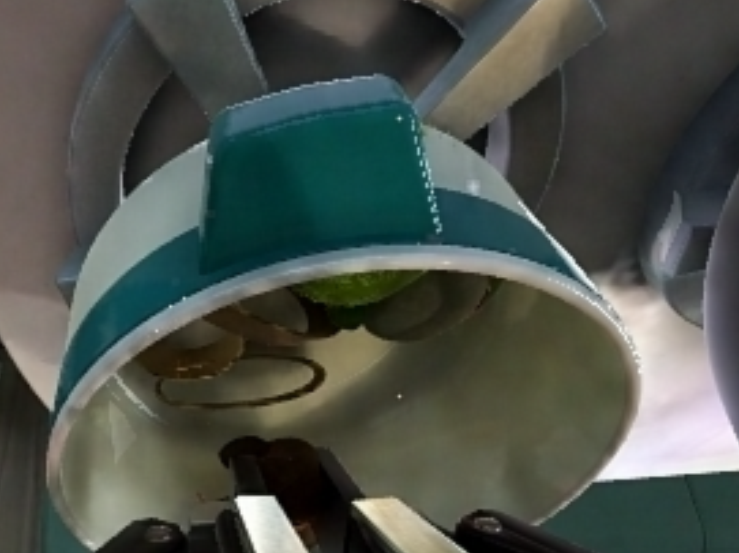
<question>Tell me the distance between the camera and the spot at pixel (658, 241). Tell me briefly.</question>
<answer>222 millimetres from the camera.</answer>
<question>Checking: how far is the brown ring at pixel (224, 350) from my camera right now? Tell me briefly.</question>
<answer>It's about 166 millimetres away.</answer>
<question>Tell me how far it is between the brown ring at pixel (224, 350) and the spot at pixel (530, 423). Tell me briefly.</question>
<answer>Looks like 82 millimetres.</answer>
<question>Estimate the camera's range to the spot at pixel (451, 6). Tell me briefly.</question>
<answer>Depth: 155 millimetres.</answer>
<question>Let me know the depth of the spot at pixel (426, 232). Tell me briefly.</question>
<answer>100 millimetres from the camera.</answer>
